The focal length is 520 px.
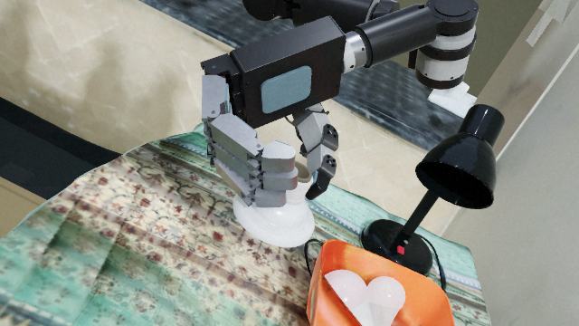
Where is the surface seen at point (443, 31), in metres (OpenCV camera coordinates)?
(0.185, -0.157, 0.625)

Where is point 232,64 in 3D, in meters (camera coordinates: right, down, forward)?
(-0.058, -0.101, 0.536)

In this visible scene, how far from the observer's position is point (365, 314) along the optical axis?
760 mm

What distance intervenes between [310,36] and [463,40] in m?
0.208

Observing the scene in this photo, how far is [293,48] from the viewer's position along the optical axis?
0.539 m

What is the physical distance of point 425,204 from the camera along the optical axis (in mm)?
1058

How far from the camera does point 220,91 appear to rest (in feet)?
1.695

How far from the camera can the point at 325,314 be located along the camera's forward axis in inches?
26.33

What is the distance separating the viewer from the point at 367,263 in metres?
0.825

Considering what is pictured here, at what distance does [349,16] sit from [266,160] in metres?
0.291

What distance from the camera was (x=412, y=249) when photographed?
105.5 centimetres

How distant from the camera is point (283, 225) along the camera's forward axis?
1.824 ft

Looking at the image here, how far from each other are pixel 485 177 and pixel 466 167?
3.4cm

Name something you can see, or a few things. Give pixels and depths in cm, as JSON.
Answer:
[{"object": "black desk lamp", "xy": [450, 168], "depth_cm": 91.4}]

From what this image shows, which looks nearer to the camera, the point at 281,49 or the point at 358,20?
the point at 281,49

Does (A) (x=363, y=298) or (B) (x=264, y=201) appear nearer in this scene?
(B) (x=264, y=201)

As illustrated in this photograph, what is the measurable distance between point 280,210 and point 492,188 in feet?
1.355

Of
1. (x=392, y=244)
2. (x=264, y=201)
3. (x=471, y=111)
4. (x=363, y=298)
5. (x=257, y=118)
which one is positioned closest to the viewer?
(x=264, y=201)
